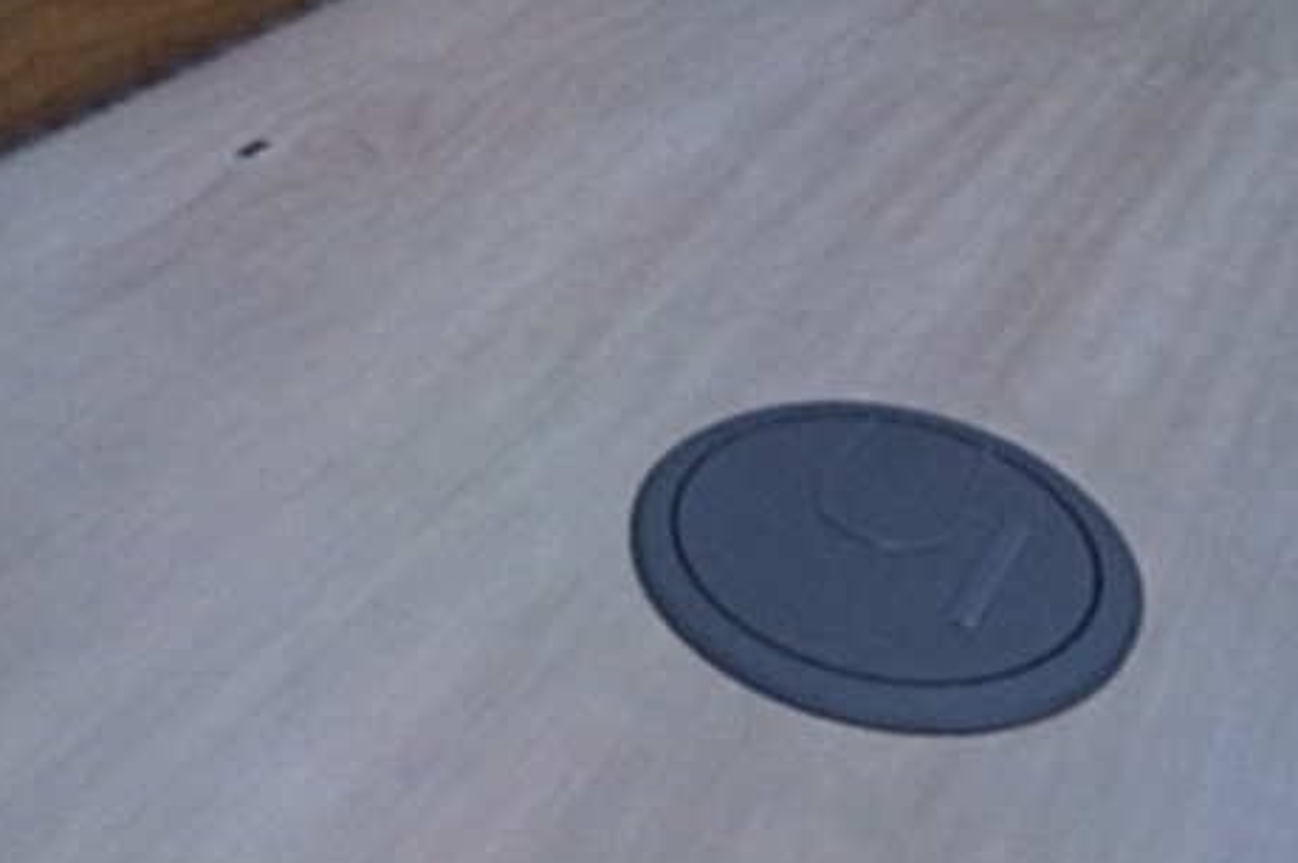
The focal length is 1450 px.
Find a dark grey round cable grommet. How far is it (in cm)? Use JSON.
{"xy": [859, 621], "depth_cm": 13.2}
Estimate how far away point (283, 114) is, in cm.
22.8
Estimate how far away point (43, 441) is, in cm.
16.0
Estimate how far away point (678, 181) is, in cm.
20.8
